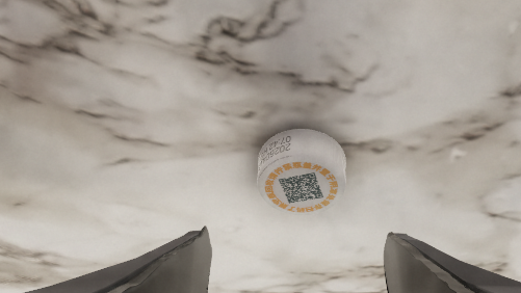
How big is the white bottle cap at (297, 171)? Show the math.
Real span ≈ 2.8 cm
Edge pixels: (258, 171), (345, 171)
Span in the image = 345 − 258 = 87 px
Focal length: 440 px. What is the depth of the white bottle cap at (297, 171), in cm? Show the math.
Distance = focal length × real span ÷ span in the image = 440 × 2.8 ÷ 87 = 14.2 cm
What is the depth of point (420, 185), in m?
0.164
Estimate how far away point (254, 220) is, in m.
0.180
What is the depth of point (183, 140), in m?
0.150
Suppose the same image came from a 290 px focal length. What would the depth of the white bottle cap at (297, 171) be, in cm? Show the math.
Distance = focal length × real span ÷ span in the image = 290 × 2.8 ÷ 87 = 9.3 cm
